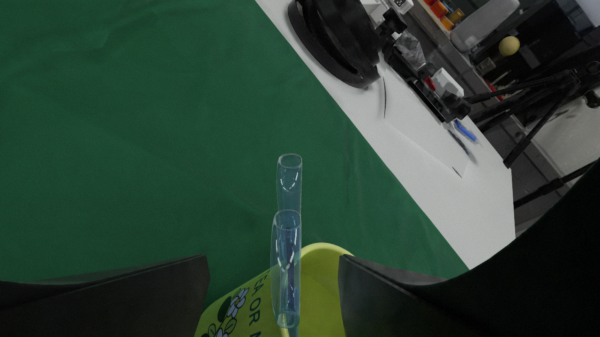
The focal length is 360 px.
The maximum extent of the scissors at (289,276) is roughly 5.9 cm.
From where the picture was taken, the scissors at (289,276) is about 10.4 cm away.
